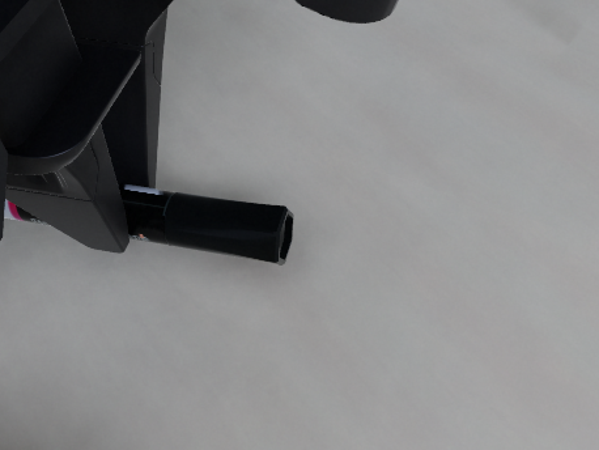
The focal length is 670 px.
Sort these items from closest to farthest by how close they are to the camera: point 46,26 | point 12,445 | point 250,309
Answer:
1. point 46,26
2. point 12,445
3. point 250,309

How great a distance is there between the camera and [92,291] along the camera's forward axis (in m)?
0.20

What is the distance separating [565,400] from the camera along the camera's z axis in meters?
0.17

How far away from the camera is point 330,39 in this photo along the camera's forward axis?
27.0 cm

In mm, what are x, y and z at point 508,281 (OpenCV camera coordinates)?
(61, 17, 192)

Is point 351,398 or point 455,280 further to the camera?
point 455,280

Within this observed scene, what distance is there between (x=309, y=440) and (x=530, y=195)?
10.7 cm

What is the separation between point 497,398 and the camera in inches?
6.65

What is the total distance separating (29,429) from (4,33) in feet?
0.37

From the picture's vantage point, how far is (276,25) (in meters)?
0.28

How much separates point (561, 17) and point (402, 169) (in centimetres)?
11.0

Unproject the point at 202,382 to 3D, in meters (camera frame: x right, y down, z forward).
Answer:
(-0.026, 0.042, 0.178)

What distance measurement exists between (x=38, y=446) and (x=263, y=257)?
73 millimetres

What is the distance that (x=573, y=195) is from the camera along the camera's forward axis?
212mm

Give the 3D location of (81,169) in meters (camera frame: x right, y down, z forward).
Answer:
(-0.044, -0.011, 0.141)

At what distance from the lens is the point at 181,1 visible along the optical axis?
0.29 meters

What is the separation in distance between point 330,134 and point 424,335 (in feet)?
0.28

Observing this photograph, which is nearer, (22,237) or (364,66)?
(22,237)

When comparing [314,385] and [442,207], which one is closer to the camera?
[314,385]

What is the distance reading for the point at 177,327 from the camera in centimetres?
18.9

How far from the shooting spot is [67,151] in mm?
108

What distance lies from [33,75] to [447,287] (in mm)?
125

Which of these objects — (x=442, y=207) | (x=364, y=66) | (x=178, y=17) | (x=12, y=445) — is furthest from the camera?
(x=178, y=17)
